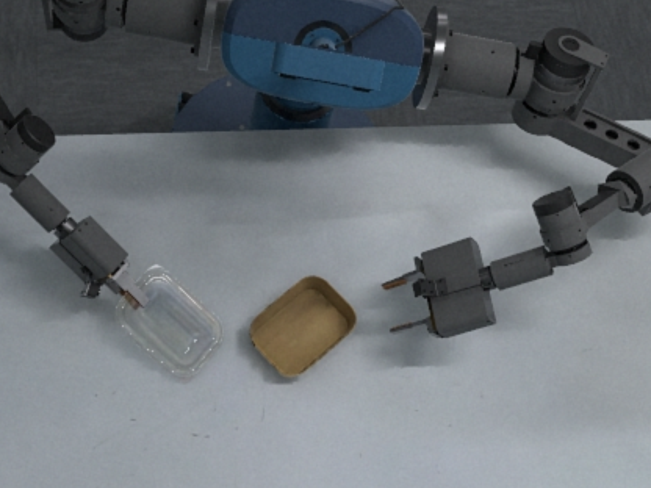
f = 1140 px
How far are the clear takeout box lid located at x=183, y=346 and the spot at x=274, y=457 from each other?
22 cm
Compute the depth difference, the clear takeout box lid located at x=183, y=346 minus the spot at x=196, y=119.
-82 cm
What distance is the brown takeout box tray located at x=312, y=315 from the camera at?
187 cm
